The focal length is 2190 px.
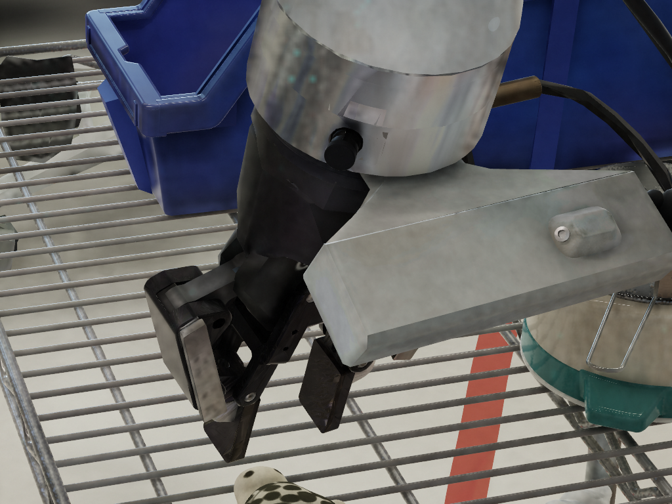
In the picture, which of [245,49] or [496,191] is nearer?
[496,191]

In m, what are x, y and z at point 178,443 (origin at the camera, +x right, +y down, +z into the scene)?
(-0.072, 0.087, 0.995)

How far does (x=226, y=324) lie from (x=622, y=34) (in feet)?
1.542

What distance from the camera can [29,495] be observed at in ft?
7.206

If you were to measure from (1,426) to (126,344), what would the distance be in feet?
0.699

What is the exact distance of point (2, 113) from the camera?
4.522 feet

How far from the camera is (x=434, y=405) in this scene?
40.56 inches

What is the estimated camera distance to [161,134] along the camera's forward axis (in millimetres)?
1136

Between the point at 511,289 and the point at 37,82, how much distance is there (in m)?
0.697

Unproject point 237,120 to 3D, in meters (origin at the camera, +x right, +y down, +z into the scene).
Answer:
(-0.053, -0.070, 1.164)

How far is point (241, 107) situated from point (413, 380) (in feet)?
4.227

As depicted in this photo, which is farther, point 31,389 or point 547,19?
point 31,389

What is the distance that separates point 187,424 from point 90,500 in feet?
0.564

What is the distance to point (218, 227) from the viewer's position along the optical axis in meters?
1.183

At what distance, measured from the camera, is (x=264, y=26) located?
748 millimetres

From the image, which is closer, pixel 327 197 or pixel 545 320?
pixel 327 197

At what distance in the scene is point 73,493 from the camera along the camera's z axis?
2204mm

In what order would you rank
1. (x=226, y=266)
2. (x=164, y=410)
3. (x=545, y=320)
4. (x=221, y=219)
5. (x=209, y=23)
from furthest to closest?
1. (x=221, y=219)
2. (x=164, y=410)
3. (x=209, y=23)
4. (x=545, y=320)
5. (x=226, y=266)

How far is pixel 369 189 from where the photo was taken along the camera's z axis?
764mm

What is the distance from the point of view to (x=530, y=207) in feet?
2.470

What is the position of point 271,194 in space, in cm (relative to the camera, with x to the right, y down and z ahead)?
(-2.3, -2.1, 78.4)

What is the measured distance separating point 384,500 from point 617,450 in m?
1.227

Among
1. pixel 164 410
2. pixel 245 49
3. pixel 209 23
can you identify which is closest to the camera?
pixel 245 49
